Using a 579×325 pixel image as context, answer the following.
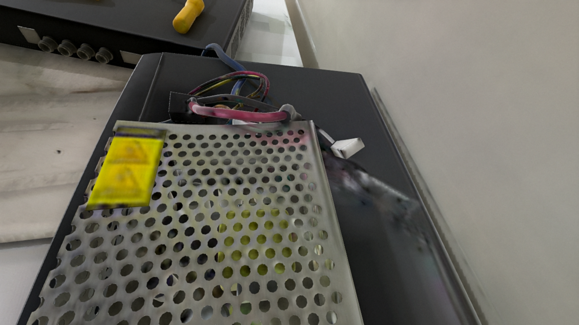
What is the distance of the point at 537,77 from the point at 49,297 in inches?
8.56

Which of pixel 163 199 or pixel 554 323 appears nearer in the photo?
pixel 163 199

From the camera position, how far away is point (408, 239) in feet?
0.477

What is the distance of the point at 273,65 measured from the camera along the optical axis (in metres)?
0.228

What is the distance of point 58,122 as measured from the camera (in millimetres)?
190

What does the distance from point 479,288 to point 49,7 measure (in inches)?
15.71

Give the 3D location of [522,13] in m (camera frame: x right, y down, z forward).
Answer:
(0.125, -0.080, 0.127)

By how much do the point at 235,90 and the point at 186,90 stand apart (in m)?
0.045

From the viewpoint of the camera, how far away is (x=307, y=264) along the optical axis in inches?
3.33

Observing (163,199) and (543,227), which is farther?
(543,227)

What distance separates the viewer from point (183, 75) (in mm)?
195

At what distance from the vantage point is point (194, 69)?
20.2 cm

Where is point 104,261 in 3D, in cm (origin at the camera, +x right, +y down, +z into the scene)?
(-5.8, 3.1, 7.4)

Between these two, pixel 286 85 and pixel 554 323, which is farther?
pixel 286 85

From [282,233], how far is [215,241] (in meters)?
0.045

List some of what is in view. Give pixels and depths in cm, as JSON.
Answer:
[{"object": "coloured wires", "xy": [191, 113], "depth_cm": 16.1}, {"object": "yellow screwdriver", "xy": [187, 16], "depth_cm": 22.0}]

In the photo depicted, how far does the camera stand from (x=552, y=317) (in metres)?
0.118

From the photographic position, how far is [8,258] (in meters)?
0.139
